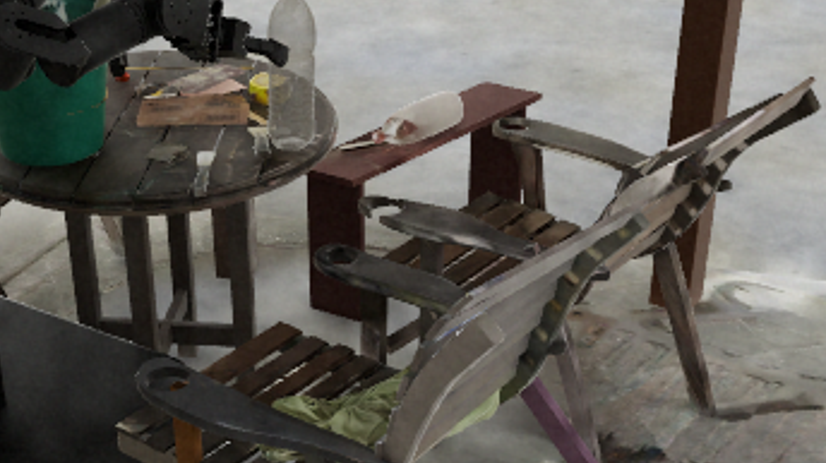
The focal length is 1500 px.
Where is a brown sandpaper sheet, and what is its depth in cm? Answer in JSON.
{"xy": [212, 106], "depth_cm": 299.1}
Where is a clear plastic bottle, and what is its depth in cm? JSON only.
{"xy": [294, 82], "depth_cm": 275.1}
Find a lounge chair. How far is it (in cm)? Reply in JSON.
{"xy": [510, 308], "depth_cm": 225.6}
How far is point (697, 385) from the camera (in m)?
3.220
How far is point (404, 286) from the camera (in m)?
2.654
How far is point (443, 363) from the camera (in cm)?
205.9
